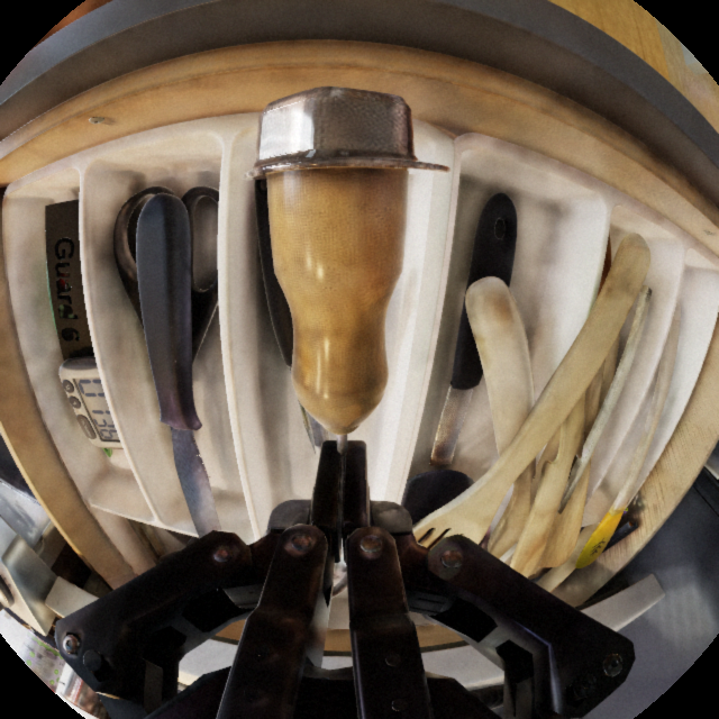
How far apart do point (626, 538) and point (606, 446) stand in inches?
7.48

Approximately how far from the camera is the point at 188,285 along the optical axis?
0.145m

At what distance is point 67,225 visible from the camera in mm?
124

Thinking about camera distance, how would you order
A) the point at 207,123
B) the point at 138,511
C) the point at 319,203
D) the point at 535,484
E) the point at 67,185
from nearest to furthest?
the point at 319,203
the point at 207,123
the point at 67,185
the point at 138,511
the point at 535,484

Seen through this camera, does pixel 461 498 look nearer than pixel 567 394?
No

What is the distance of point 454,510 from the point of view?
176 mm

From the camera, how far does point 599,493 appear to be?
0.257m

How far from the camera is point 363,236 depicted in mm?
53

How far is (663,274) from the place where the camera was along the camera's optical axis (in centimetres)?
14.2

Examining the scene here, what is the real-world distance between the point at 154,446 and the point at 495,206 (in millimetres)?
285

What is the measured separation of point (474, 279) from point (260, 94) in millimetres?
140

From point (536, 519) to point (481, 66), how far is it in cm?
26.1

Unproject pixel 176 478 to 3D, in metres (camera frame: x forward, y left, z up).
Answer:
(0.229, 0.161, -0.105)

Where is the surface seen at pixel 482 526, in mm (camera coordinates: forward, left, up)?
(180, -84, -113)

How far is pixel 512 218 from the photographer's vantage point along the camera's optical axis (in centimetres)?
15.0

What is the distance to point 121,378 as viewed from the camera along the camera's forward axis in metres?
0.161

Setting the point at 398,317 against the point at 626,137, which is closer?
the point at 626,137
